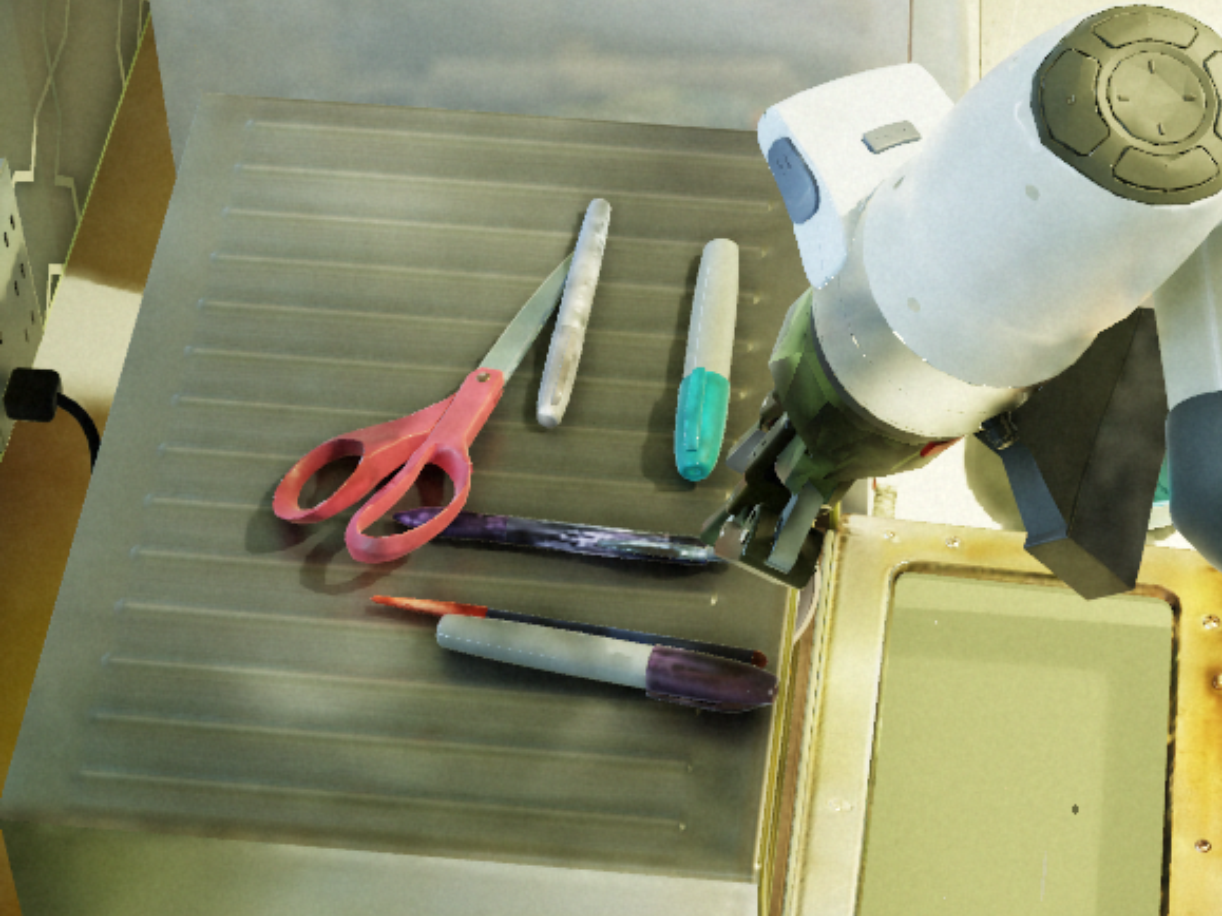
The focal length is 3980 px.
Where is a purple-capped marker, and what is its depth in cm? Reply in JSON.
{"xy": [594, 649], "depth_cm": 156.3}
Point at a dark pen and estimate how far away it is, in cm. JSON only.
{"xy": [564, 535], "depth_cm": 161.5}
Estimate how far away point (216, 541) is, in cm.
163.1
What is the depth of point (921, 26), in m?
1.834
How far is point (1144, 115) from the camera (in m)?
1.217
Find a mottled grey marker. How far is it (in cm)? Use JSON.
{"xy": [577, 296], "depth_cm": 170.4}
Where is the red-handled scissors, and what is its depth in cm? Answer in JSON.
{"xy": [446, 421], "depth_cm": 165.1}
